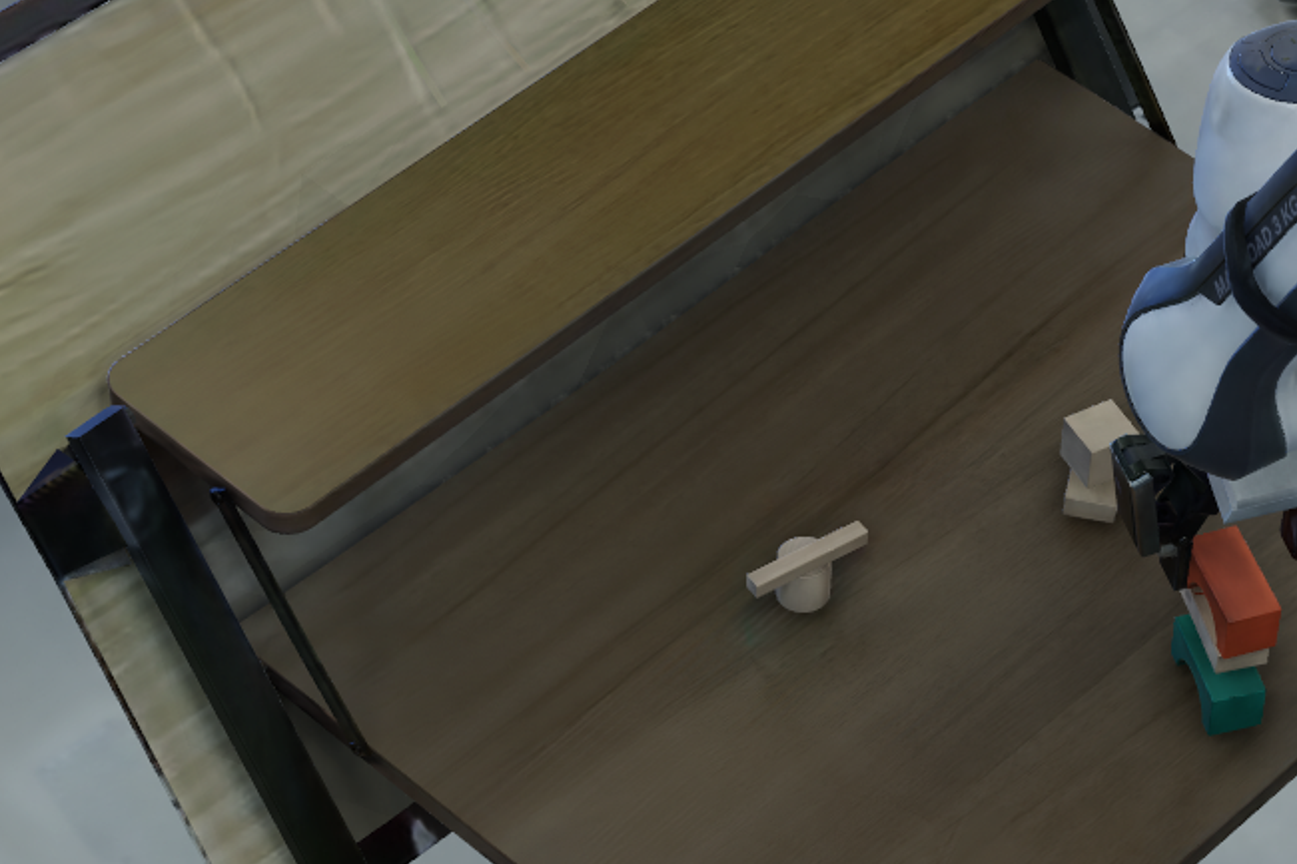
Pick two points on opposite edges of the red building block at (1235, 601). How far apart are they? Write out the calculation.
Physical size: about 6.7 cm
Edge pixels: (1203, 533), (1259, 650)
Apparent size = sqrt((1259 - 1203)^2 + (650 - 533)^2) = 130 px
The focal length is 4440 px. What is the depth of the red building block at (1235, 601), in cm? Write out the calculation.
Depth = focal length * physical size / apparent size = 4440 * 6.7 / 130 = 228.8 cm
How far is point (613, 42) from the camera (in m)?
2.45
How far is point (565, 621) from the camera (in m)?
2.34
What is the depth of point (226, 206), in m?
2.32
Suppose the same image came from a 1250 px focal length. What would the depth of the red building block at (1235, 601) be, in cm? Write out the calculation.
Depth = focal length * physical size / apparent size = 1250 * 6.7 / 130 = 64.4 cm
